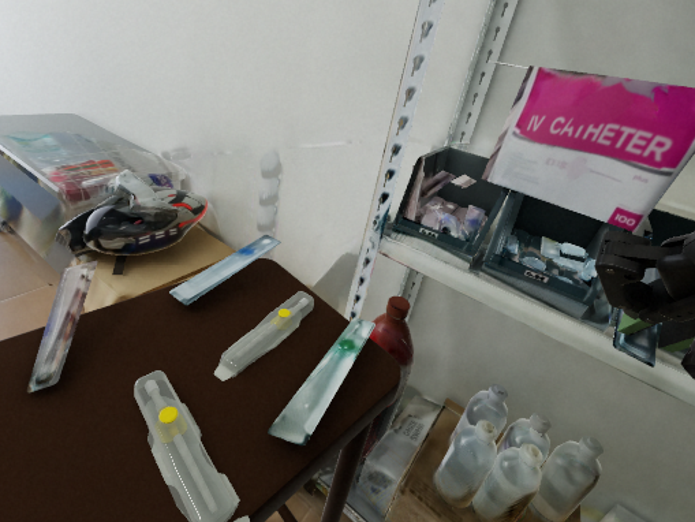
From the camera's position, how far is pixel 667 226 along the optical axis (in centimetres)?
50.6

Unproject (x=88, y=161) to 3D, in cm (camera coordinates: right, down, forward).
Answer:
(-90.5, -35.0, 115.9)

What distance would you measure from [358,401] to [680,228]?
51.1 centimetres

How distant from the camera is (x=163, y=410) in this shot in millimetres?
257

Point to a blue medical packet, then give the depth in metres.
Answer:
(251, 253), 0.411 metres

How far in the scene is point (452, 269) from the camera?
498mm

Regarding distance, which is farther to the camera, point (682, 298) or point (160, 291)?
point (160, 291)

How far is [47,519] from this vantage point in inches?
8.18

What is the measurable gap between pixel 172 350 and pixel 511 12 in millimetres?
733

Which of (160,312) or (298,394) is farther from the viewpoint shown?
(160,312)

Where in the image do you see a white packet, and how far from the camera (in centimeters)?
[175,429], 25.1 centimeters

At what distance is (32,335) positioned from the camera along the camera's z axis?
0.979 ft

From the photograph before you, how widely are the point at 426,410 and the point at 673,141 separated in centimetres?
79.7

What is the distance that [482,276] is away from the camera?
483 millimetres

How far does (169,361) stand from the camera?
0.31m

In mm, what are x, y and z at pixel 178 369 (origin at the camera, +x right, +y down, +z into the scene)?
(-143, 88, 302)

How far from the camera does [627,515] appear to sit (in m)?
0.83

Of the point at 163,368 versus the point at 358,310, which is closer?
the point at 163,368

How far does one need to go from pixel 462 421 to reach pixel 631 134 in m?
0.67
